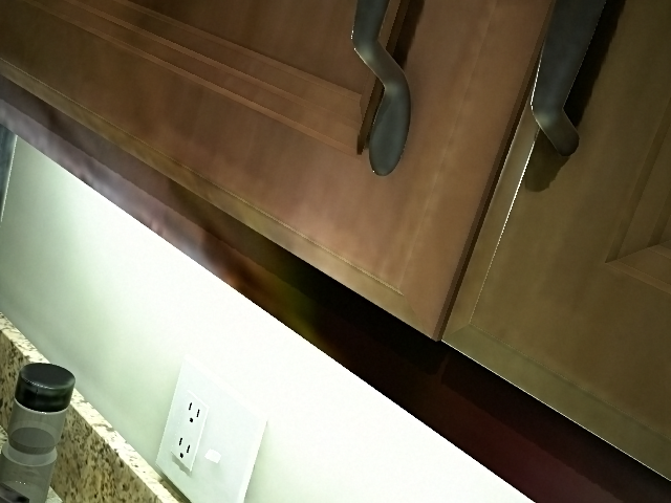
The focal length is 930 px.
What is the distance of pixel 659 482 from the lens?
8.82 inches

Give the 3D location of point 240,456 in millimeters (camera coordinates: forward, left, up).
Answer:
(800, 82, -177)

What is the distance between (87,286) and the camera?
3.285ft

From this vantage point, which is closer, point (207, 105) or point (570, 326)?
point (570, 326)

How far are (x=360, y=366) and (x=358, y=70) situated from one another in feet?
0.30

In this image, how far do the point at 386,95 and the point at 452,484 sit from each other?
451 mm

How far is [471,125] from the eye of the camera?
0.25 m

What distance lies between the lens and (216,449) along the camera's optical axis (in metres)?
0.82

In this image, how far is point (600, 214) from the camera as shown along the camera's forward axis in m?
0.21

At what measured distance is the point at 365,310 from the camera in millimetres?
293

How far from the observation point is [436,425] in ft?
0.89

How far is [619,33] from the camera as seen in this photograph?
21.2 centimetres

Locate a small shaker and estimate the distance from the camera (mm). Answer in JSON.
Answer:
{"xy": [37, 384], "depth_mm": 909}

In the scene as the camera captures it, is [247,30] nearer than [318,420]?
Yes

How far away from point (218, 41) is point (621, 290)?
18.2 centimetres

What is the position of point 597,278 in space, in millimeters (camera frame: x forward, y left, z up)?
(215, -61, -6)

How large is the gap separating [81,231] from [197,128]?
726 mm

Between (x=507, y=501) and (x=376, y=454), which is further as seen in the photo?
(x=376, y=454)
